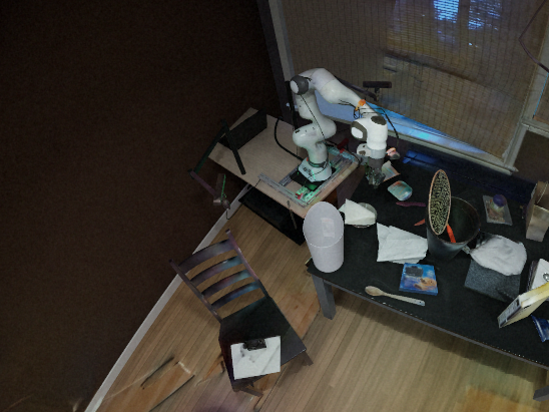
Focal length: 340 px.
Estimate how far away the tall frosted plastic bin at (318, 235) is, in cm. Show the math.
Actual size ≈ 36.5 cm
Opposite edges: (323, 201), (323, 271)
Size in the image = 271 - 201 = 70 px
Distance from the camera = focal length · actual size / size in the image = 340 · 36.5 / 70 = 177.3 cm
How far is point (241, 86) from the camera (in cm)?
255.1
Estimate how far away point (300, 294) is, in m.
2.509
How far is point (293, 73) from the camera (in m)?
2.772
